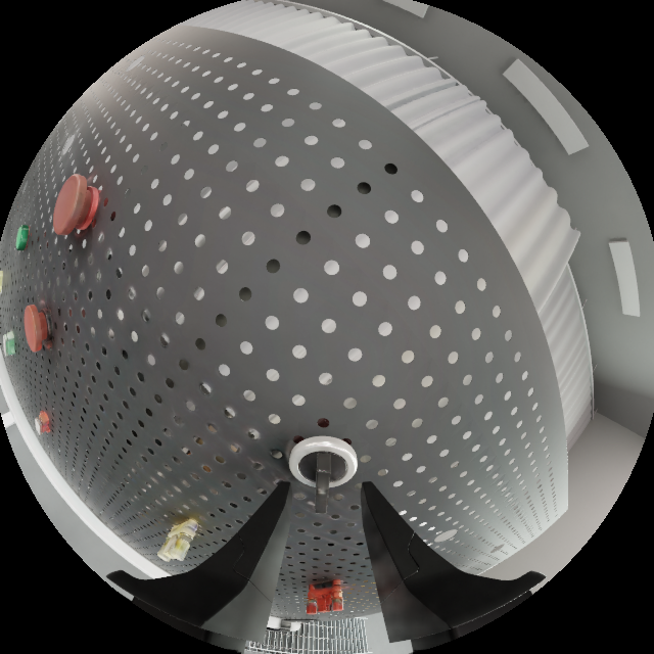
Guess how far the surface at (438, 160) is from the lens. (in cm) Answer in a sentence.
The depth at the surface at (438, 160) is 7.7 cm.

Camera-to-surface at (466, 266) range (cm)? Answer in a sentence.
The camera is separated from the surface at (466, 266) by 8.6 cm.

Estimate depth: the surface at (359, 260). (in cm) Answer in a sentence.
In this image, the depth of the surface at (359, 260) is roughly 8.6 cm.

